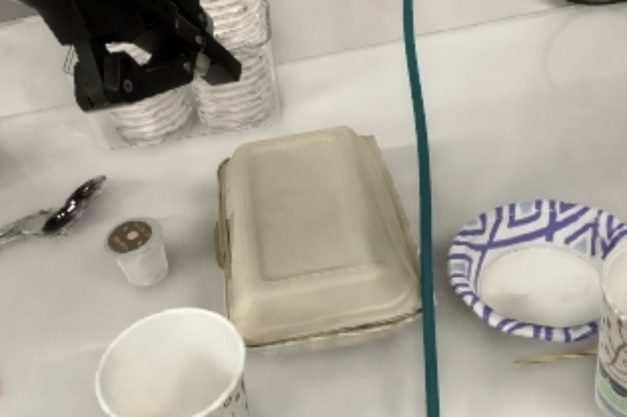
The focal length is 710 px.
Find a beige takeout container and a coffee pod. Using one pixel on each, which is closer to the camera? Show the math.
Beige takeout container: pixel (314, 286), depth: about 50.0 cm
Coffee pod: pixel (144, 264), depth: about 60.5 cm
Depths: 50.0 < 60.5
Closer: beige takeout container
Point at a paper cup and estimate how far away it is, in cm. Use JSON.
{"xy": [174, 384], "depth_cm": 47.8}
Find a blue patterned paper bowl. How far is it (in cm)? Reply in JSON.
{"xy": [522, 292], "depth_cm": 56.3}
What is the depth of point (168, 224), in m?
0.682
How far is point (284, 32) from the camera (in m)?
0.840
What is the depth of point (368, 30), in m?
0.854
